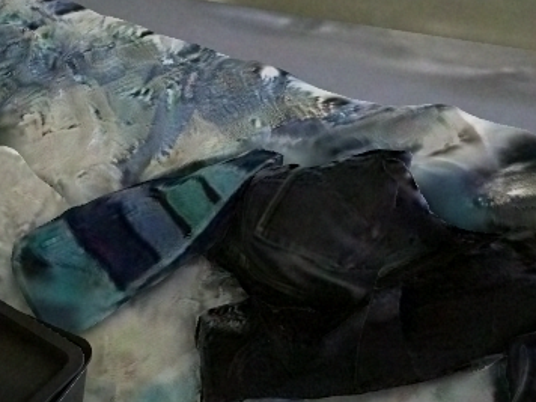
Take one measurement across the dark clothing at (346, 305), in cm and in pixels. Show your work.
Real size ≈ 29.1 cm
Endpoints: (326, 164), (359, 394)
Size in the image = √((359 − 326)² + (394 − 164)²) = 232 px
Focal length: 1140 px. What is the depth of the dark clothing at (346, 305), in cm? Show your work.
Depth = focal length × real size / size in the image = 1140 × 29.1 / 232 = 143.0 cm
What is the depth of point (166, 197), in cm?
152.6
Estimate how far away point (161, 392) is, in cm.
138.9
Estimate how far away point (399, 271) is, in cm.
140.5
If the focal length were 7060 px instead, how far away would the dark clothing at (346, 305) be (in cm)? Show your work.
Depth = focal length × real size / size in the image = 7060 × 29.1 / 232 = 885.5 cm
